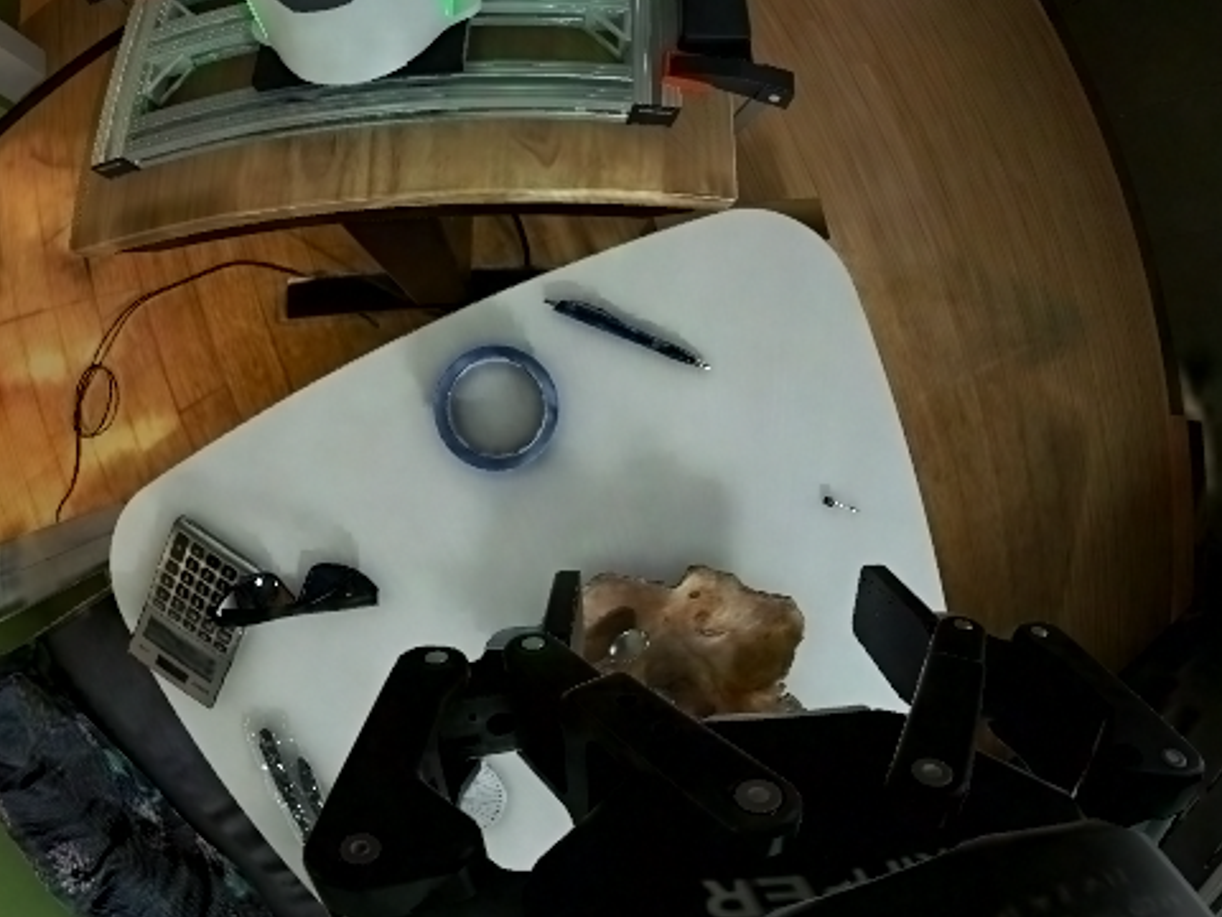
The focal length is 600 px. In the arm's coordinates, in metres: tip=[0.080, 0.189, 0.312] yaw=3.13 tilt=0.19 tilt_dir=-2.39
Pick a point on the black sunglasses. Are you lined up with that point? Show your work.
Black sunglasses: pixel (347, 587)
Spot straight below the gripper: (593, 470)
Offset right in the picture ≈ -0.207 m
Offset up in the picture ≈ -0.089 m
Picture right, in the arm's axes = (cos(yaw), sin(yaw)) = (cos(3.13), sin(3.13)) = (-1.000, 0.012)
Picture up, in the arm's axes = (-sin(yaw), cos(yaw)) = (-0.012, -1.000)
Move = offset right × picture right + offset up × picture up = -0.207 × (-1.000, 0.012) + (-0.089) × (-0.012, -1.000) = (0.208, 0.087) m
Target = tip + move = (0.080, 0.189) + (0.208, 0.087) = (0.288, 0.276) m
Length of the move = √(0.208² + 0.087²) = 0.225 m
Lined up (within 0.02 m)? 0.225 ≥ 0.02, so no
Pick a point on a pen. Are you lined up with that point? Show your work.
Pen: pixel (596, 319)
Spot straight below the gripper: (593, 470)
Offset right in the picture ≈ 0.003 m
Offset up in the picture ≈ 0.118 m
Picture right, in the arm's axes = (cos(yaw), sin(yaw)) = (cos(3.13), sin(3.13)) = (-1.000, 0.012)
Picture up, in the arm's axes = (-sin(yaw), cos(yaw)) = (-0.012, -1.000)
Move = offset right × picture right + offset up × picture up = 0.003 × (-1.000, 0.012) + 0.118 × (-0.012, -1.000) = (-0.004, -0.118) m
Target = tip + move = (0.080, 0.189) + (-0.004, -0.118) = (0.076, 0.071) m
Length of the move = √((-0.004)² + (-0.118)²) = 0.118 m
Lined up (within 0.02 m)? 0.118 ≥ 0.02, so no
